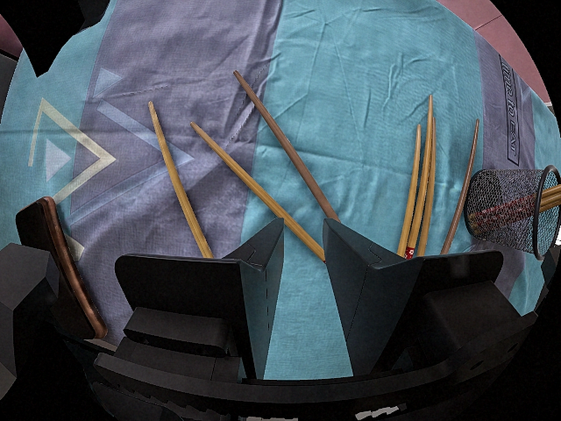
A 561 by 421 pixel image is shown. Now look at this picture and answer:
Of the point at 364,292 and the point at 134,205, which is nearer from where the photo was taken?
the point at 364,292

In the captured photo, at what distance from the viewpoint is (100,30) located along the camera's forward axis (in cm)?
14.4

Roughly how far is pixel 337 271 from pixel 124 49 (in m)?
0.253

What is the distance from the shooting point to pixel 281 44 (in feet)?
0.556

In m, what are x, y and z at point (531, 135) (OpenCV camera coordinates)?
(0.410, -0.122, 0.215)

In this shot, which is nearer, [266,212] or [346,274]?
[346,274]

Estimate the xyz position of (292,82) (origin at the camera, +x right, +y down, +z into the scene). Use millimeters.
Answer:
(10, -105, 176)

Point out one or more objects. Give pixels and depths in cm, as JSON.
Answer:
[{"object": "black mesh cup", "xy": [489, 182], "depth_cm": 20.9}, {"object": "plain brown chopstick", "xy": [319, 199], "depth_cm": 18.3}, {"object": "wooden chopstick", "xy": [186, 203], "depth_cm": 17.2}]

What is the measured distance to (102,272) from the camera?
17.8 centimetres

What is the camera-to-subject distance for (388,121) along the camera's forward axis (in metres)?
0.188

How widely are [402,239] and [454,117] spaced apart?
15.0cm

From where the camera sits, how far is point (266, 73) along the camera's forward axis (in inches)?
6.78

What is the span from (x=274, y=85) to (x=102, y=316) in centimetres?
28.1

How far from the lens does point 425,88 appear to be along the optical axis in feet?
0.617

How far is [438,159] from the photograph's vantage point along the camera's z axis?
19.9 cm

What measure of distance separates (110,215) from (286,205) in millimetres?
154

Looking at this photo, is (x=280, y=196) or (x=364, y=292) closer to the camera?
(x=364, y=292)

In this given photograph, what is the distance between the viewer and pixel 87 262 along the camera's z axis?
17.4 cm
